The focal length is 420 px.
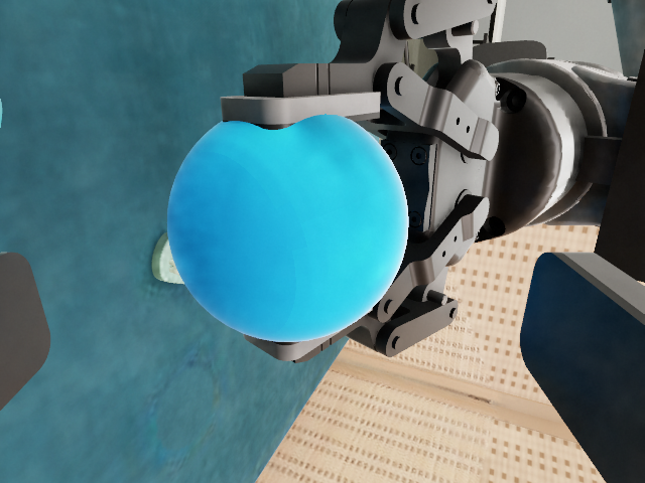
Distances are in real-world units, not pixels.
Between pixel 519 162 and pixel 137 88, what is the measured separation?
0.221 meters

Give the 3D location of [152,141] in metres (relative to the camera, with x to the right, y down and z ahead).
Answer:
(-0.111, -0.066, 0.272)

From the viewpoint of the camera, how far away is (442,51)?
15.3cm

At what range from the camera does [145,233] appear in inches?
10.96

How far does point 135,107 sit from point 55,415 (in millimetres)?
187

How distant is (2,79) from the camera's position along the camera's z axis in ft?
0.617

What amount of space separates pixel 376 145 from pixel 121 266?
0.219m

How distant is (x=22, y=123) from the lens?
19.8cm

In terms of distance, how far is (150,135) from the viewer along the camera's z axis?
27.0 cm

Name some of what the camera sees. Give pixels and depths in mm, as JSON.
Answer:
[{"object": "blue ball", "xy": [334, 221], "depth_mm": 84}]

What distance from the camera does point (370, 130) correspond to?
6.01 inches

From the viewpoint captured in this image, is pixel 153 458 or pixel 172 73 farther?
pixel 153 458

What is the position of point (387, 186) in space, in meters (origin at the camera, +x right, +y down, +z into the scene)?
(0.015, -0.012, 0.094)

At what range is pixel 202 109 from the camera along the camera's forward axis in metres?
0.311

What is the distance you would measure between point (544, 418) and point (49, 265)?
84.1cm

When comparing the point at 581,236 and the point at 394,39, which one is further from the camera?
the point at 581,236

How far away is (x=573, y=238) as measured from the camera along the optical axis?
66.9 centimetres

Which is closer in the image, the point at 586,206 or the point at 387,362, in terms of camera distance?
the point at 586,206
